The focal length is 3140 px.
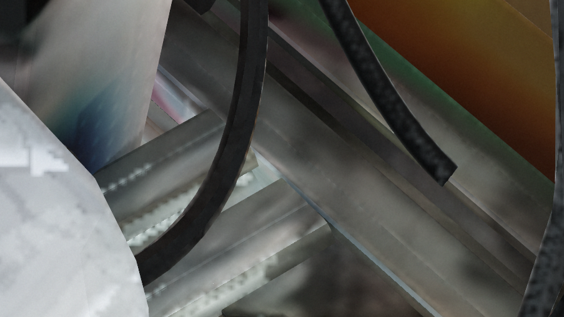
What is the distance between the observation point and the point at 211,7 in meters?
0.774

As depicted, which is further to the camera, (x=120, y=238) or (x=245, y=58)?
(x=245, y=58)

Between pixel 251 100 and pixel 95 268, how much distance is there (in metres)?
0.235

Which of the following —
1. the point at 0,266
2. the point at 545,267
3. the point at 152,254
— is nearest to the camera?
the point at 0,266

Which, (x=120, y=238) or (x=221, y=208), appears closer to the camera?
(x=120, y=238)

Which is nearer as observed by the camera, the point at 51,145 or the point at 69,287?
the point at 69,287

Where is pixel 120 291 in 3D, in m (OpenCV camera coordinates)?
(-0.019, 0.015, 0.362)

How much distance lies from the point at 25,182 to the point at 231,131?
9.09 inches

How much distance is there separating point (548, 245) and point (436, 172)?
74 mm

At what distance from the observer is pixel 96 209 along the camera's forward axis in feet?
1.205

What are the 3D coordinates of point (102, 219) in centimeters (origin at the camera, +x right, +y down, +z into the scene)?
(-2.1, 0.7, 36.7)

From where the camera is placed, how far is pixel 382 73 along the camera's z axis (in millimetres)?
662

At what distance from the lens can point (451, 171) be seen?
66.4 centimetres

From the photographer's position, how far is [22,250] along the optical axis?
1.144 feet

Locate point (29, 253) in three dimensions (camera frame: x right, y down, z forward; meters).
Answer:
(-0.028, 0.011, 0.349)

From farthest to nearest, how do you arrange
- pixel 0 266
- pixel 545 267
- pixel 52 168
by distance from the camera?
1. pixel 545 267
2. pixel 52 168
3. pixel 0 266

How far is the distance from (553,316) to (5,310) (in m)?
0.292

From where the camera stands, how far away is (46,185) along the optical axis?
1.182 ft

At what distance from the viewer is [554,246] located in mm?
594

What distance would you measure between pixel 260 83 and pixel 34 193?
0.784 feet

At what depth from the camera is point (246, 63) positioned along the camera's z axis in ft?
1.953

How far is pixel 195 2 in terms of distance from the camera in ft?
2.541

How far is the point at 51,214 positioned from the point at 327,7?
0.304 meters
